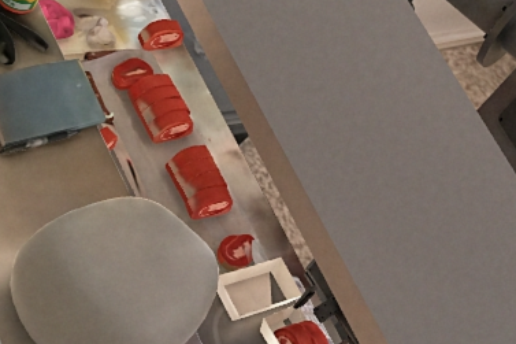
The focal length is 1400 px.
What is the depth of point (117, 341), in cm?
195.0
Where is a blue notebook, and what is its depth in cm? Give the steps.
Location: (59, 97)
Opposite edges: (36, 64), (53, 134)
Apparent size = √((53 − 36)² + (134 − 64)²) = 72 px
Physical size ≈ 12.3 cm
Depth = focal length × physical size / apparent size = 1400 × 12.3 / 72 = 239.2 cm
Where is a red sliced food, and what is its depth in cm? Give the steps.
Location: (210, 199)
Opposite edges: (187, 210), (229, 196)
Apparent size = √((229 − 187)² + (210 − 196)²) = 44 px
Physical size ≈ 8.4 cm
Depth = focal length × physical size / apparent size = 1400 × 8.4 / 44 = 267.3 cm
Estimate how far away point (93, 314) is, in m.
1.944
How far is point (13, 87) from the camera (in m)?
2.247
